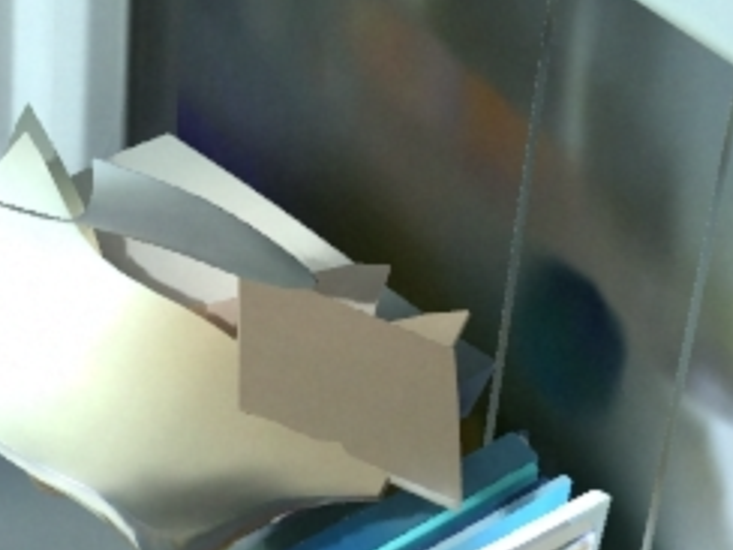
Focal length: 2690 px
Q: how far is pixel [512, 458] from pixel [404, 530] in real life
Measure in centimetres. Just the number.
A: 6.7
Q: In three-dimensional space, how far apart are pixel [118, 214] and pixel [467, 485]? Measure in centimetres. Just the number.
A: 18.5
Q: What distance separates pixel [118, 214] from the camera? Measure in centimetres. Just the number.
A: 106.4
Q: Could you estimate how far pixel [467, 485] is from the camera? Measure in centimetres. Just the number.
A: 111.2
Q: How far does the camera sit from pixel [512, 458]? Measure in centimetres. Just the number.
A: 112.9
